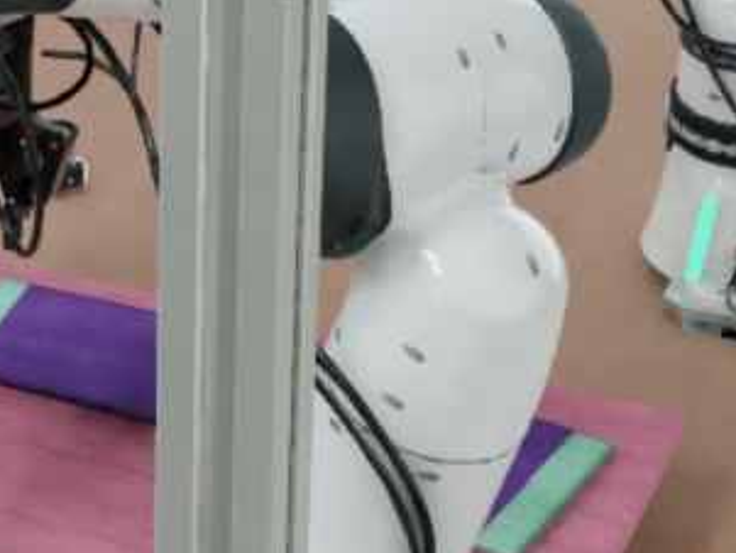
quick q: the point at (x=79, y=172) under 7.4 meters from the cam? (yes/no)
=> Yes
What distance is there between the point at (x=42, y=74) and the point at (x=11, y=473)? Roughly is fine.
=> It comes to 0.7 meters.
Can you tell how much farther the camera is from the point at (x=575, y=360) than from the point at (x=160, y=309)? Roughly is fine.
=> Roughly 1.8 meters farther from the camera.
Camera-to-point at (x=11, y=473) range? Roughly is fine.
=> It's 2.8 meters away.
